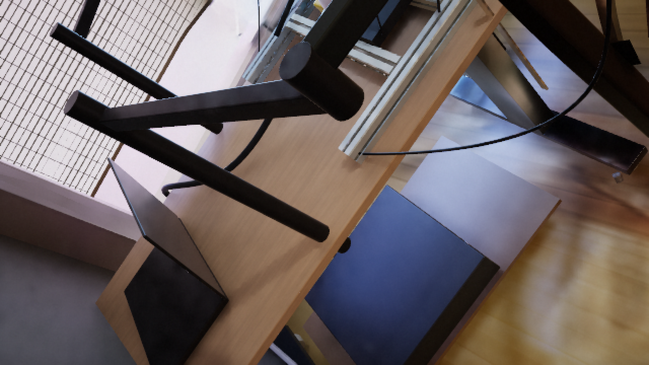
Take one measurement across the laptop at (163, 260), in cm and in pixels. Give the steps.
True span ≈ 39.2 cm
Edges: (135, 179), (194, 348)
Span in pixels = sqrt((194 - 135)^2 + (348 - 179)^2) = 179 px
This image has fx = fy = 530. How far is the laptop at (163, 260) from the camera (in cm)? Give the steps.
Distance = focal length * true span / span in pixels = 530 * 39.2 / 179 = 116.1 cm
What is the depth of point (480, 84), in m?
1.431
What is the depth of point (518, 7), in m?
0.538
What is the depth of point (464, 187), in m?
1.575
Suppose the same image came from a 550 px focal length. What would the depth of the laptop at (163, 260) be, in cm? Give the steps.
Distance = focal length * true span / span in pixels = 550 * 39.2 / 179 = 120.4 cm
